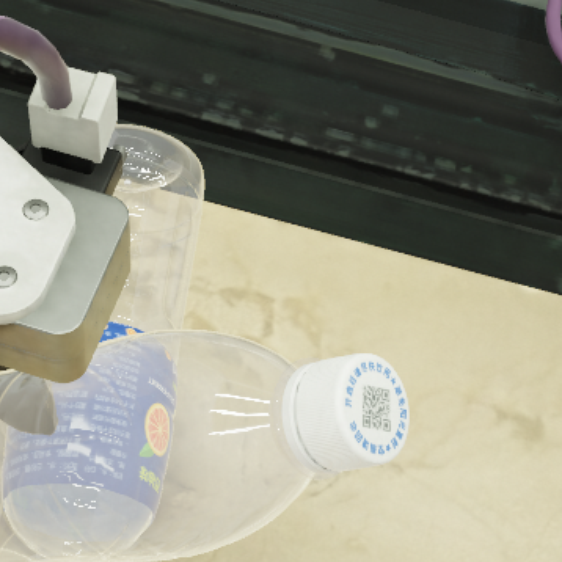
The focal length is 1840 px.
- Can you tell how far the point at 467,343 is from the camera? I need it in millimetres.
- 808 mm
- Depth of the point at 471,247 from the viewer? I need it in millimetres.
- 847 mm
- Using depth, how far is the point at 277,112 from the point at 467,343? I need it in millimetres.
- 140 mm
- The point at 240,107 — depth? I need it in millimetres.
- 848 mm
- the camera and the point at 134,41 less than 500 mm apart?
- no
